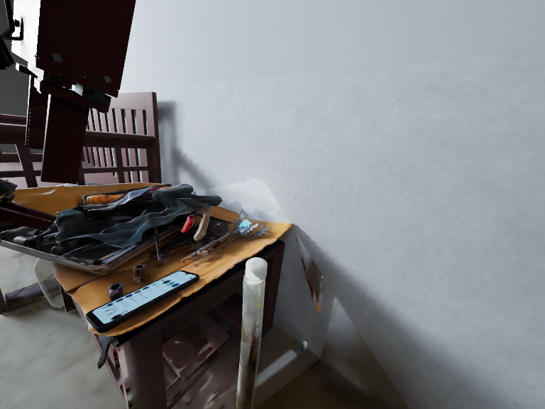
How far from the camera would you say the black smartphone near (123, 309) is? (in centimetres) -> 30 centimetres
What is the depth value of the dark crumpled cloth near (181, 202)? (in centimetres) -> 61 centimetres
Depth estimate for point (139, 53), please. (in centimetres) -> 105 centimetres
Estimate depth: point (531, 4). (in centimetres) -> 31 centimetres
Taking point (40, 15) as the reference, how far behind it is point (4, 118) in depth? (in centimetres) -> 123 centimetres
